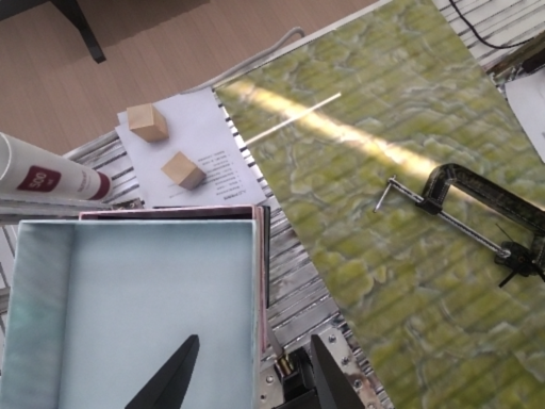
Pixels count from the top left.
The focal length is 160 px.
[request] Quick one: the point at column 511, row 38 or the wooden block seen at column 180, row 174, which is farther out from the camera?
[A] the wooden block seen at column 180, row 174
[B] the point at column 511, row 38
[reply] B
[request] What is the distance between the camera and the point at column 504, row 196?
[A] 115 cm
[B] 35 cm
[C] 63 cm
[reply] B
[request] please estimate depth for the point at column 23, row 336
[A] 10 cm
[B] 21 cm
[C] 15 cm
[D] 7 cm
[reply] A
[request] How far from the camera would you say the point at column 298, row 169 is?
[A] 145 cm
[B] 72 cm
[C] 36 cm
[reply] C
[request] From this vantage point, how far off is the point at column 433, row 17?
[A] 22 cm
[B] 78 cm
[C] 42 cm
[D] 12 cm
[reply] C
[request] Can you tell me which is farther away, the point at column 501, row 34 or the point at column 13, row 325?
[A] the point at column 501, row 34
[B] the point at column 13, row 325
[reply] A
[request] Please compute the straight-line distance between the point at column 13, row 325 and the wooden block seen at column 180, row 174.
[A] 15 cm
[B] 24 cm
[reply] B
